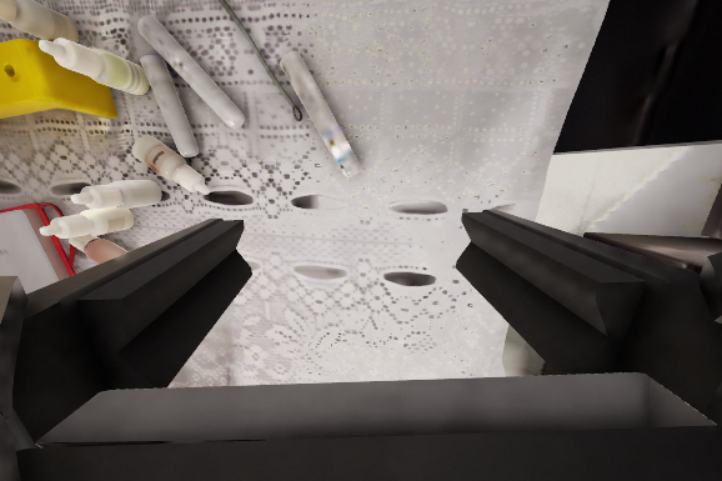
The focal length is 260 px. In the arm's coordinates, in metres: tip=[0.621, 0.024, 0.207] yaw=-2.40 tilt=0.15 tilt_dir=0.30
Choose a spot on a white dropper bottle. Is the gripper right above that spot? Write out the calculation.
White dropper bottle: pixel (43, 19)
Where the gripper would land: (368, 200)
Offset right in the picture: about -0.243 m
Offset up in the picture: about 0.142 m
Picture right, in the arm's axes = (cos(yaw), sin(yaw)) = (cos(-2.40), sin(-2.40)) = (-0.737, -0.675)
Picture up, in the arm's axes = (-sin(yaw), cos(yaw)) = (0.675, -0.737)
Move = offset right * picture right + offset up * picture up = -0.243 * (-0.737, -0.675) + 0.142 * (0.675, -0.737) = (0.275, 0.059) m
New position = tip + move = (0.621, 0.024) + (0.275, 0.059) = (0.896, 0.083) m
Length of the move = sqrt(0.275^2 + 0.059^2) = 0.281 m
Lined up (within 0.02 m)? 0.281 >= 0.02, so no
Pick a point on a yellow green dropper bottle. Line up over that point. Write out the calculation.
Yellow green dropper bottle: pixel (131, 79)
Where the gripper would land: (368, 200)
Offset right in the picture: about -0.187 m
Offset up in the picture: about 0.101 m
Picture right, in the arm's axes = (cos(yaw), sin(yaw)) = (cos(-2.40), sin(-2.40)) = (-0.737, -0.675)
Picture up, in the arm's axes = (-sin(yaw), cos(yaw)) = (0.675, -0.737)
Move = offset right * picture right + offset up * picture up = -0.187 * (-0.737, -0.675) + 0.101 * (0.675, -0.737) = (0.206, 0.052) m
New position = tip + move = (0.621, 0.024) + (0.206, 0.052) = (0.827, 0.076) m
Length of the move = sqrt(0.206^2 + 0.052^2) = 0.212 m
Lined up already (within 0.02 m)? 0.212 >= 0.02, so no
